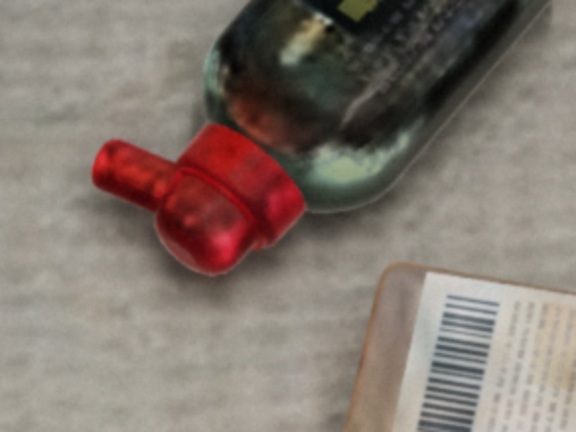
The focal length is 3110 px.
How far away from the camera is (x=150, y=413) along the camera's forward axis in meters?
0.678

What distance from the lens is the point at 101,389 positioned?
2.235ft

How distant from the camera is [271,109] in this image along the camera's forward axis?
67.1cm

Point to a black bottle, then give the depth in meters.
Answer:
(344, 20), 0.678 meters

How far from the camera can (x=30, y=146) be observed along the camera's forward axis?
709 mm

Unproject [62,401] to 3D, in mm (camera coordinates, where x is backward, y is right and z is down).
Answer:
(-681, -50, 41)

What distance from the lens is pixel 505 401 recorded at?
61.7 centimetres

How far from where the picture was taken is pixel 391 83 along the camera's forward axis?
0.672 meters

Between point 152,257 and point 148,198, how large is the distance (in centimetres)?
2.4

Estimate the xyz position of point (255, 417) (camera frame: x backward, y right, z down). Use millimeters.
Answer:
(-676, -7, 44)

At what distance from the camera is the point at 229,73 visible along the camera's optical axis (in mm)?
676

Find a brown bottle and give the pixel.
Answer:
[563, 411]

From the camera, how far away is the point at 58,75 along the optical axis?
71.6 centimetres
